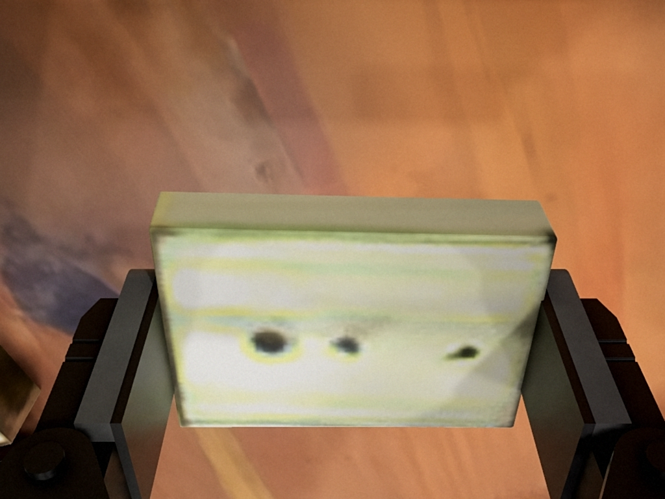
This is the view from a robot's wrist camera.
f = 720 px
nearest pick (the small pale wooden block @ [415, 344], the point at [215, 104]): the small pale wooden block @ [415, 344]
depth of the point at [226, 325]: 12.4 centimetres
distance from camera to the point at [560, 108]: 18.5 centimetres
less depth (the point at [275, 227] vs the point at [401, 124]): the point at [275, 227]
the point at [426, 468] z-depth: 27.2 centimetres
